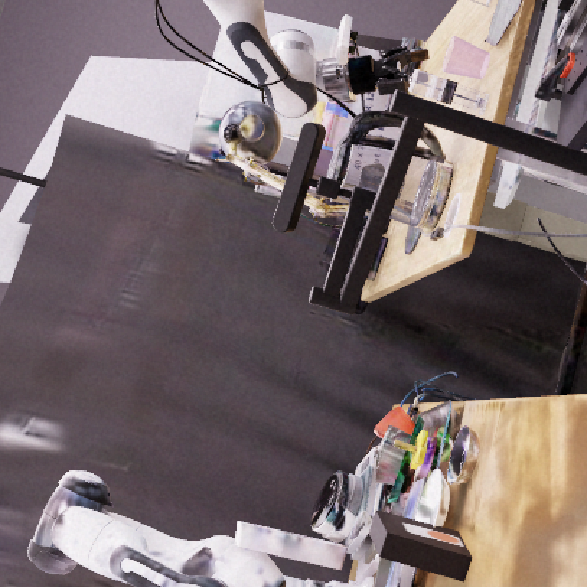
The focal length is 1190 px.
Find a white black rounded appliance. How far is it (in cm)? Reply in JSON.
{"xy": [329, 521], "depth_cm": 254.6}
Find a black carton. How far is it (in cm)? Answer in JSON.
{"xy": [444, 557], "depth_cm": 195.5}
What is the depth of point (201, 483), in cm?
344.9
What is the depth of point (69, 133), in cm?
335.4
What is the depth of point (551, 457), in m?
1.716
